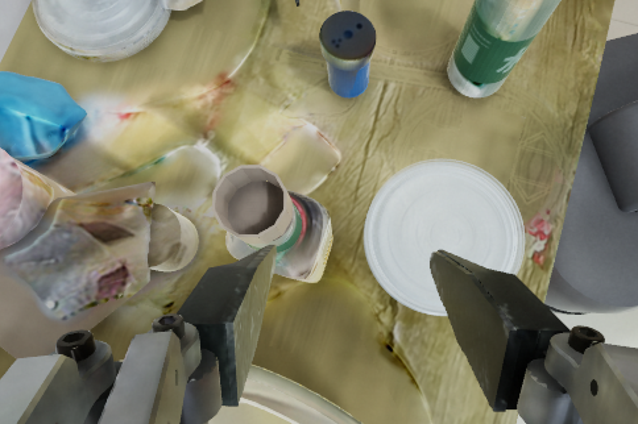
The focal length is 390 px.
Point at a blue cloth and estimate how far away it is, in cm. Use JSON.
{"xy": [52, 113], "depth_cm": 36.2}
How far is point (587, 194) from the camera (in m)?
0.782
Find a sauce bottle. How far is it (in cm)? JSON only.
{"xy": [262, 203], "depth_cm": 20.0}
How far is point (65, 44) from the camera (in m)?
0.397
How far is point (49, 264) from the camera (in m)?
0.303
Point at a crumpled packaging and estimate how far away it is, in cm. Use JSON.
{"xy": [66, 258], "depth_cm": 30.6}
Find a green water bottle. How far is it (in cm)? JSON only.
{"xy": [518, 25], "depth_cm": 29.1}
